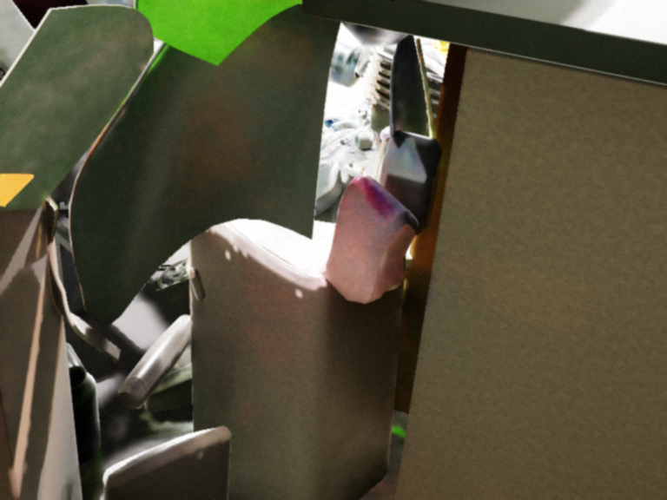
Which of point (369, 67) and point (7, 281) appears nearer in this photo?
point (7, 281)

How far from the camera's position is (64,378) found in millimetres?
703

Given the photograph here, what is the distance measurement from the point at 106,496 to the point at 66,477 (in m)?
0.05

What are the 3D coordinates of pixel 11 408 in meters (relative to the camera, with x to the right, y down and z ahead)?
(-0.230, 0.113, 0.563)

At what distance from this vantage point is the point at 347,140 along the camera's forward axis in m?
0.95

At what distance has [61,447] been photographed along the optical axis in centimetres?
70.3

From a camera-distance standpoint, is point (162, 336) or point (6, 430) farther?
point (162, 336)

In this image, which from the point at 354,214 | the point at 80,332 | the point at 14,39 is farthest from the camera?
the point at 14,39

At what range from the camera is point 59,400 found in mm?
690

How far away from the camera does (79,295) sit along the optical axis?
3.519ft

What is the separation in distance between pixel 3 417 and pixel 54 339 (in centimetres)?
12.1

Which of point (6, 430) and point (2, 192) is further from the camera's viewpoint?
point (6, 430)

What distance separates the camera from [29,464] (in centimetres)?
61.0

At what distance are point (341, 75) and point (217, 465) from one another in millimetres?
611

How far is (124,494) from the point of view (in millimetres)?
695

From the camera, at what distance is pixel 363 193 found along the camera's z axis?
62.5cm

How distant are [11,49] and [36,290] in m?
0.37

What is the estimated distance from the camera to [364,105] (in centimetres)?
104.3

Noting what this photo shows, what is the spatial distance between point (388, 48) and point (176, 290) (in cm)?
37.0

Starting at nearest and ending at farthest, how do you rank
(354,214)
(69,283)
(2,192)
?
(2,192) < (354,214) < (69,283)

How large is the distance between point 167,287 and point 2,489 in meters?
0.30

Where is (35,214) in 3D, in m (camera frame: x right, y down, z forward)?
(-0.225, -0.027, 0.594)

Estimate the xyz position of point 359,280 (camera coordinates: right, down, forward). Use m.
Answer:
(0.021, 0.025, 0.631)
